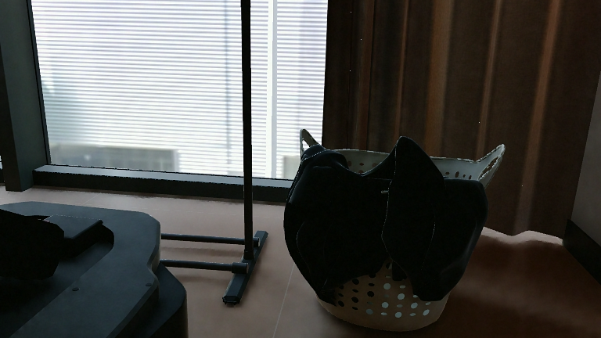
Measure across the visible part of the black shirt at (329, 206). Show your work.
True span ≈ 27.7 cm
Endpoints: (317, 144), (344, 283)
Span in the image = √((344 - 317)² + (283 - 144)²) = 142 px
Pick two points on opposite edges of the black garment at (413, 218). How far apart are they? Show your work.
True span ≈ 19.8 cm
Endpoints: (375, 194), (471, 254)
Span in the image = √((471 - 375)² + (254 - 194)²) = 113 px
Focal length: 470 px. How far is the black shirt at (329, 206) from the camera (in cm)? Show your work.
Depth = focal length · true span / span in the image = 470 · 27.7 / 142 = 91.7 cm
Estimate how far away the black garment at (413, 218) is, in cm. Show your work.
Depth = focal length · true span / span in the image = 470 · 19.8 / 113 = 82.4 cm
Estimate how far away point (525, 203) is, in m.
1.376
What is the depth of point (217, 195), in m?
1.673
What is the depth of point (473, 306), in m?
1.049
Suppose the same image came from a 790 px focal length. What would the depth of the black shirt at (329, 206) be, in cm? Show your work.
Depth = focal length · true span / span in the image = 790 · 27.7 / 142 = 154.1 cm
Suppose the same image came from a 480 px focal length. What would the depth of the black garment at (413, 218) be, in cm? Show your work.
Depth = focal length · true span / span in the image = 480 · 19.8 / 113 = 84.1 cm
